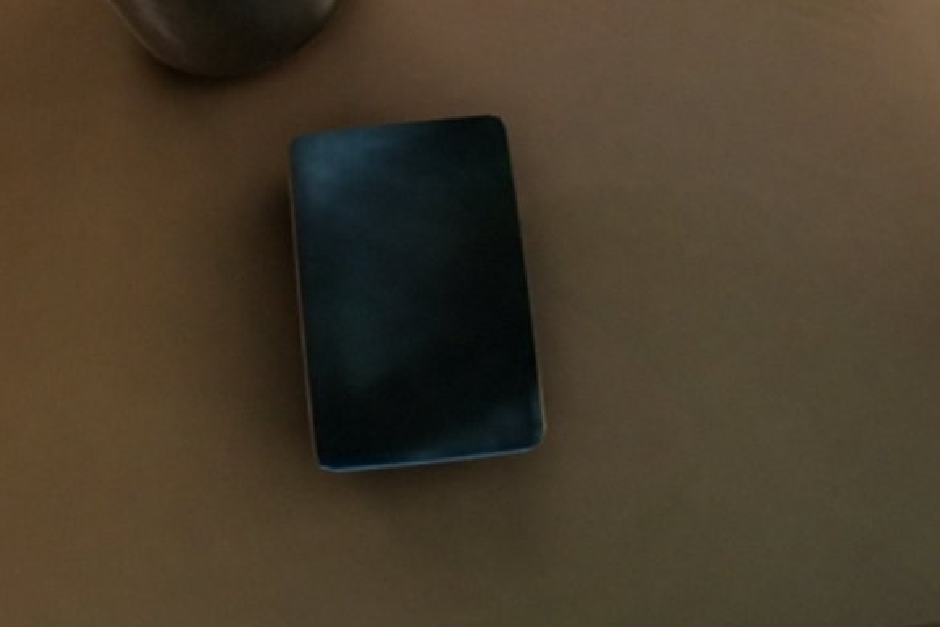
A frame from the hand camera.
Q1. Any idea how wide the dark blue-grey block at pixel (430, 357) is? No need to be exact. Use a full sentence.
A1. The real width of the dark blue-grey block at pixel (430, 357) is roughly 5 centimetres.

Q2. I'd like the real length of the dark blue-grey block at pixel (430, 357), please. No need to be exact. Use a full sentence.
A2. The overall length of the dark blue-grey block at pixel (430, 357) works out to 8 centimetres.

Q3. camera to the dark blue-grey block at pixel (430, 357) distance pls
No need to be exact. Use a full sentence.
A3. In camera coordinates, the dark blue-grey block at pixel (430, 357) has a depth of 15 centimetres.

